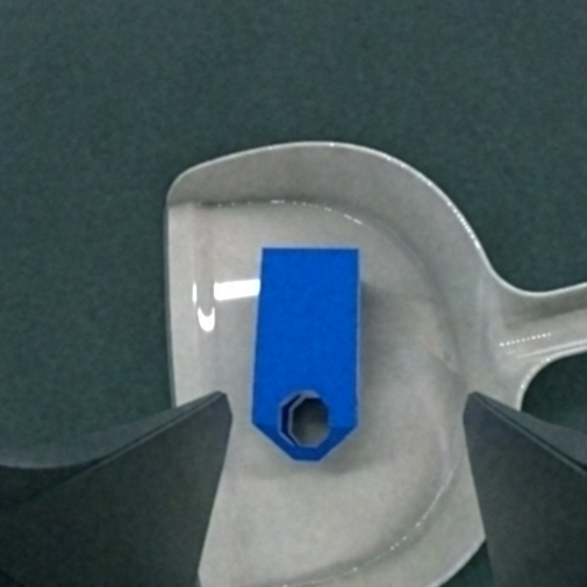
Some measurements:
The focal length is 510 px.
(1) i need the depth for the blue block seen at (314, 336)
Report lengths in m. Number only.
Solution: 0.214
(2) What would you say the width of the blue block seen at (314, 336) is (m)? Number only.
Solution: 0.045
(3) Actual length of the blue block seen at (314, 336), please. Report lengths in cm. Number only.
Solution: 9.5
